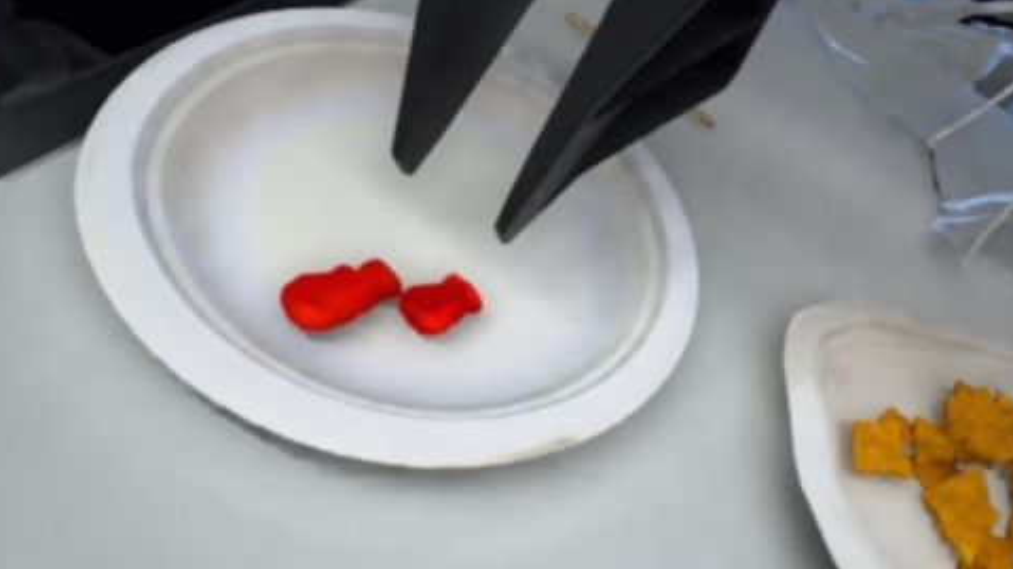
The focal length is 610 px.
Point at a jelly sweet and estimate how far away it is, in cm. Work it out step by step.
Location: (356, 299)
Edges: (283, 309), (401, 282)
Size in the image = √((401 − 283)² + (309 − 282)²) = 121 px
Real size ≈ 2.8 cm
Depth = focal length × real size / size in the image = 610 × 2.8 / 121 = 14.1 cm
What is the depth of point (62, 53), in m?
0.48
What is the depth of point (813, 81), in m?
0.31
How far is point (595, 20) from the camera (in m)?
0.26
